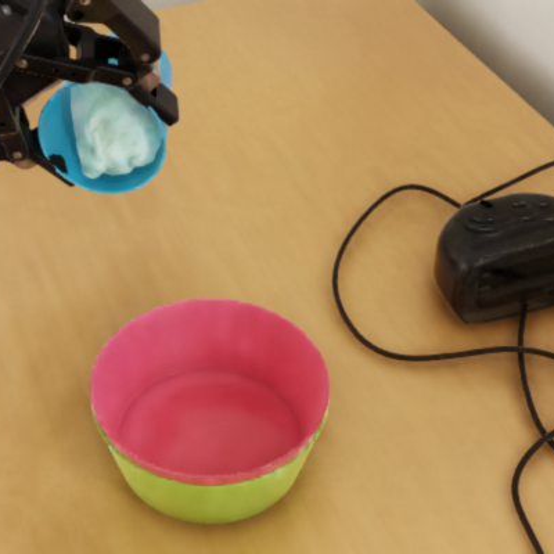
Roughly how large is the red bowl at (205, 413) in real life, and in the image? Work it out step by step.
True span ≈ 12.0 cm
Edge pixels: (90, 391), (329, 391)
Span in pixels = 329 - 90 = 239 px
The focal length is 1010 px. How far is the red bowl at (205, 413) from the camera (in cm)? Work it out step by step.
Distance = focal length · true span / span in pixels = 1010 · 12.0 / 239 = 50.7 cm
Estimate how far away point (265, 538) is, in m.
0.493
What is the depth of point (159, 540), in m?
0.495
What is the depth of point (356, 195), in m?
0.691
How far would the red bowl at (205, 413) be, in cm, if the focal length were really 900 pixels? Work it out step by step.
Distance = focal length · true span / span in pixels = 900 · 12.0 / 239 = 45.2 cm
